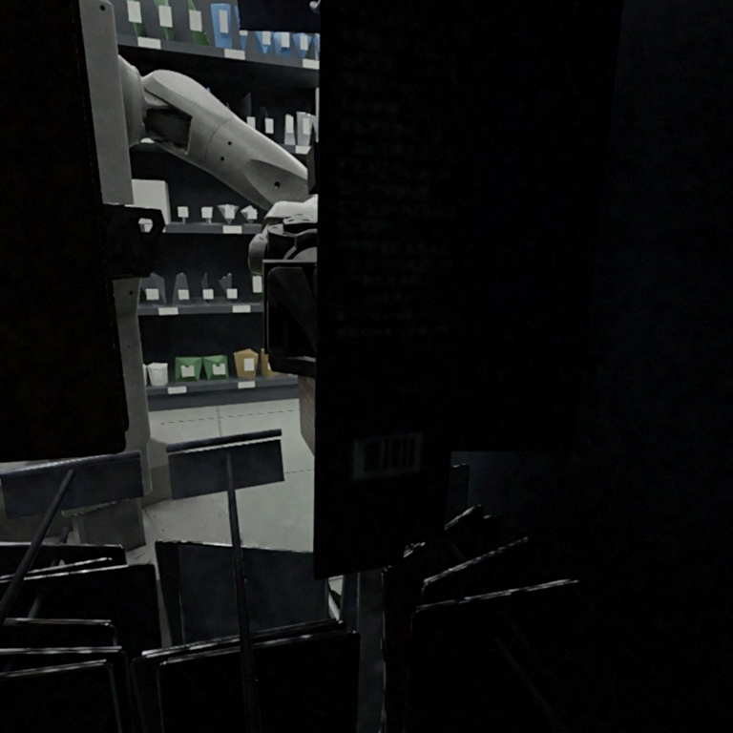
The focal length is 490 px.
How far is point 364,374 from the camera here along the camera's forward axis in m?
0.245

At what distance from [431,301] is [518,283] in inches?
3.32

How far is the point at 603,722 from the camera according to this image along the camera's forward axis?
0.343 meters

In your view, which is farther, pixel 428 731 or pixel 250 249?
pixel 250 249

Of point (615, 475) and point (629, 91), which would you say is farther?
point (615, 475)

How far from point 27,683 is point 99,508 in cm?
84.7

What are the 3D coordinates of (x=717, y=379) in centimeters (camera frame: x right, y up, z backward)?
(17.9, -0.7, -24.9)

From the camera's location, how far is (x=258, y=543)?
1.474 meters

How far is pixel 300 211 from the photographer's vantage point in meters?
0.493

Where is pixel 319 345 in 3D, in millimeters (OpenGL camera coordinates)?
(-23, 10, -233)

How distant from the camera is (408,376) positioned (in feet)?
0.831

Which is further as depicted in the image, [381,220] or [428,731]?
[428,731]

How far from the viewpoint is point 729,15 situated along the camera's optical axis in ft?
0.755

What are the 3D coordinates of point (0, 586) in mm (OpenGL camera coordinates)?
(-232, -140, -309)

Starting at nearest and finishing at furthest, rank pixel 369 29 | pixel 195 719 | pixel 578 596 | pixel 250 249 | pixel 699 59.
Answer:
1. pixel 369 29
2. pixel 699 59
3. pixel 195 719
4. pixel 578 596
5. pixel 250 249

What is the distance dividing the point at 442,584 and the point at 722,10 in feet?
1.118

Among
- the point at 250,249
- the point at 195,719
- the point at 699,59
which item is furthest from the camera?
the point at 250,249

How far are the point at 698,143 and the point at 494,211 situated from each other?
0.341ft

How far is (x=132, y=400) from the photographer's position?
96.9 centimetres

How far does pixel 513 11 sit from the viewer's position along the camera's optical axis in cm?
26.5

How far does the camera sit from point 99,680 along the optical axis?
0.256 m

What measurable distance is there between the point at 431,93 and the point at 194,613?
0.365 m

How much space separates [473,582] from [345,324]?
0.673 ft
